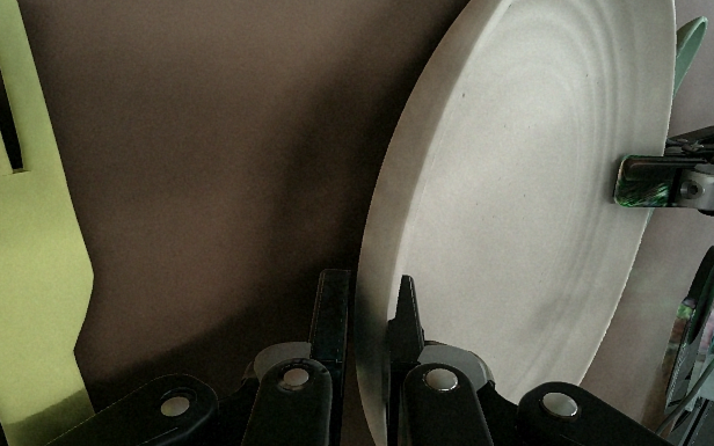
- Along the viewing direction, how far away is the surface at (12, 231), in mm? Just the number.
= 76
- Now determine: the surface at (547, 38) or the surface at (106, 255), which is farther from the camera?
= surface at (547, 38)
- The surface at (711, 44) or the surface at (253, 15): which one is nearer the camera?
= surface at (253, 15)
